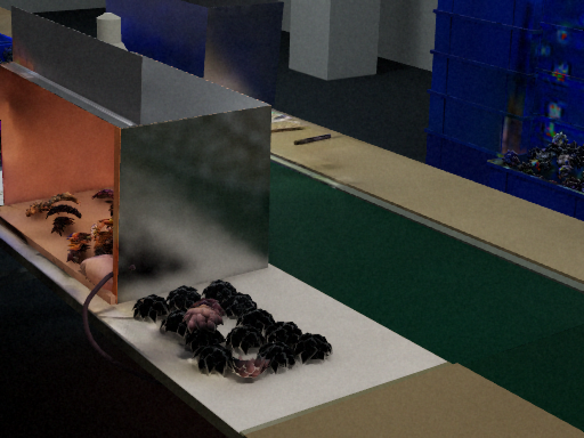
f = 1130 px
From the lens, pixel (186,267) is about 6.3 ft away.
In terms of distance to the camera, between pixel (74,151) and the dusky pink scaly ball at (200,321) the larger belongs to pixel (74,151).
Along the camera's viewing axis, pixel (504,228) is 7.5 ft out.
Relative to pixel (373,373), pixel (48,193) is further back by 2.2 ft.
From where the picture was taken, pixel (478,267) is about 6.9 ft away.
